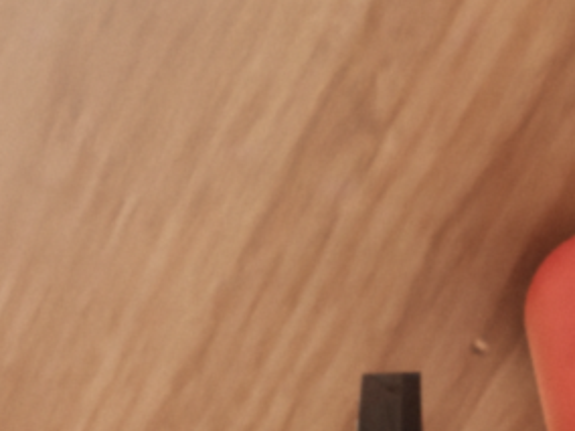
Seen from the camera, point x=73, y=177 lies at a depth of 21.3 cm.
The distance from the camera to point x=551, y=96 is 20.2 cm.
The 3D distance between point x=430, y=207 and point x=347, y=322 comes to 2.4 cm.
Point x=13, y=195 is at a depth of 21.5 cm.
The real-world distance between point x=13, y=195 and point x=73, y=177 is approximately 1.0 cm.
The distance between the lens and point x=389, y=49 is 20.2 cm.
